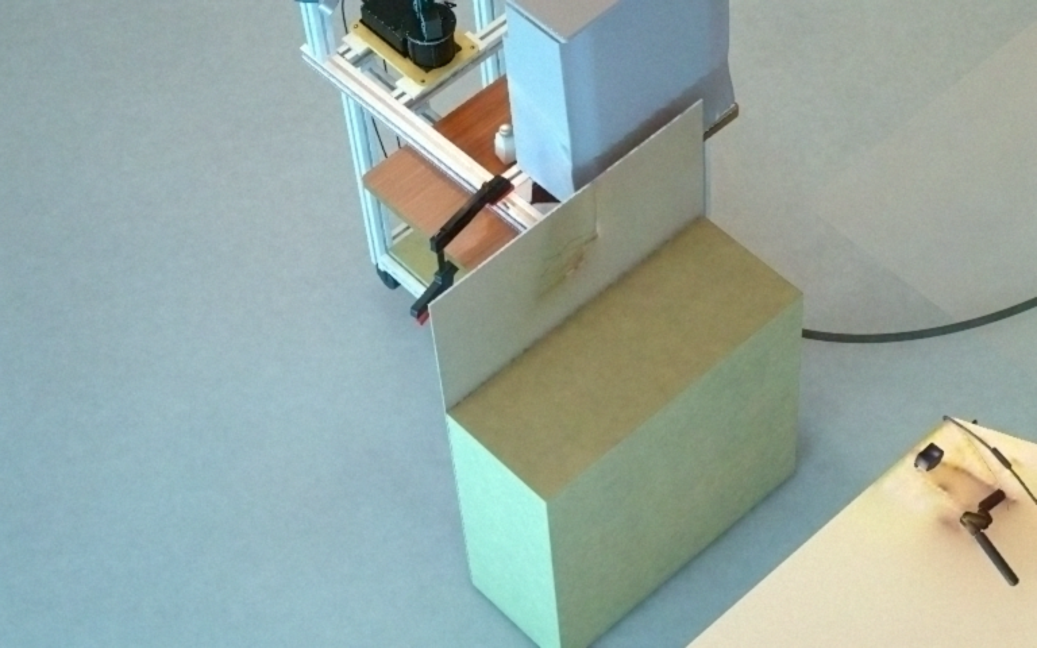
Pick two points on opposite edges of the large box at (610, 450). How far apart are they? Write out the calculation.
Physical span ~ 82.3 cm
Opposite edges: (471, 568), (800, 291)
Apparent span = sqrt((800 - 471)**2 + (568 - 291)**2) = 430 px
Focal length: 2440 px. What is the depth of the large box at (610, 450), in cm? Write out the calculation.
Depth = focal length * physical span / apparent span = 2440 * 82.3 / 430 = 467.0 cm
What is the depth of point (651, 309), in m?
4.36
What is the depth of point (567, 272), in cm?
426.7
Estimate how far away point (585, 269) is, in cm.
430.5
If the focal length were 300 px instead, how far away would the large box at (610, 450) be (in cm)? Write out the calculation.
Depth = focal length * physical span / apparent span = 300 * 82.3 / 430 = 57.4 cm
